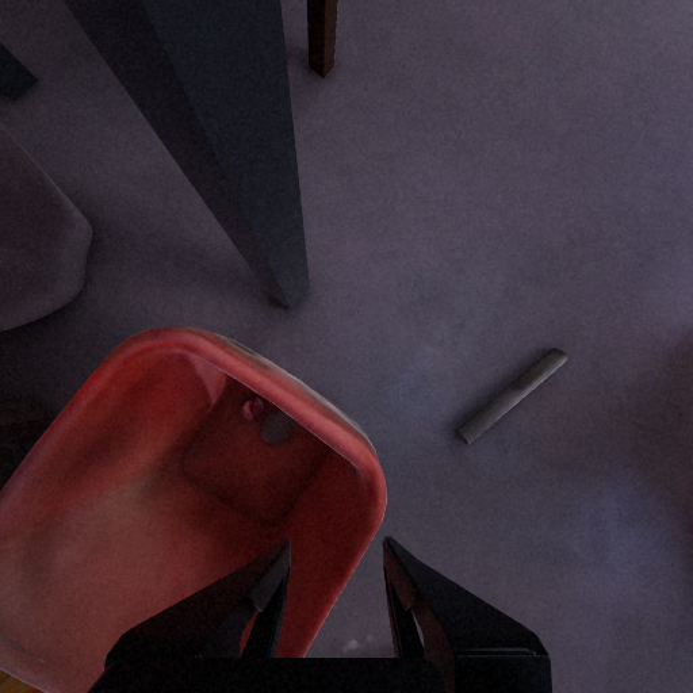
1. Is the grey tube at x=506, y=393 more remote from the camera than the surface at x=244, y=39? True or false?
true
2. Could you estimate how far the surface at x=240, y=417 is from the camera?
Close to 12.4 in.
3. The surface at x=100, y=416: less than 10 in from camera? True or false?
true
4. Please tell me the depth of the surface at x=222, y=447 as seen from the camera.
Maybe 12.2 in.
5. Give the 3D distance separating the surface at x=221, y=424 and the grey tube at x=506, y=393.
15.4 in
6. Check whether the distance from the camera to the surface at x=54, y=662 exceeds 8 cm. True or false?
true
